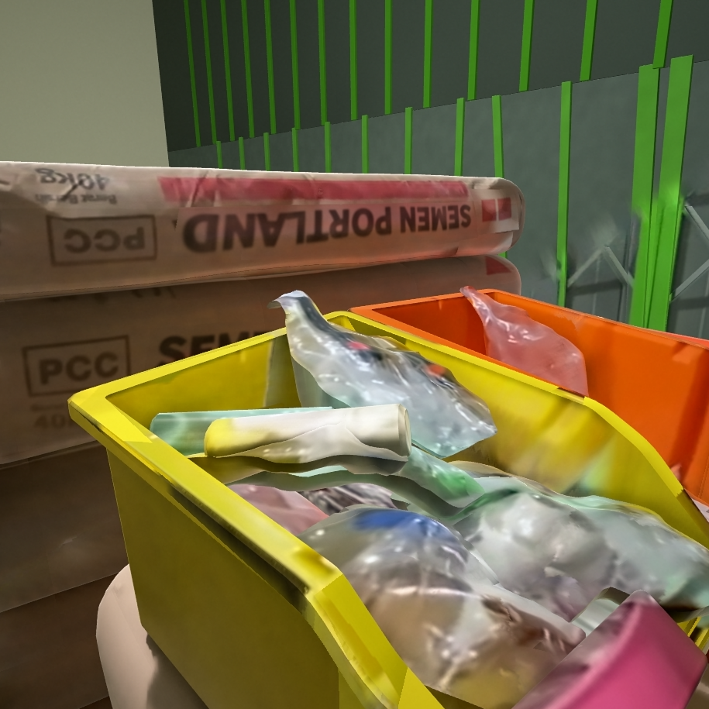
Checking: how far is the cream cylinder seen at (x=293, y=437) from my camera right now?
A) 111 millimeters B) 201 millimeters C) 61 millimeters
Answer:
B
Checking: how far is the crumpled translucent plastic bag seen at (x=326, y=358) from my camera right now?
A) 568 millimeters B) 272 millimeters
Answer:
B
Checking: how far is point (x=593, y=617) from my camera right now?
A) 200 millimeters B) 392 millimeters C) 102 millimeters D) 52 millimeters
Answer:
A
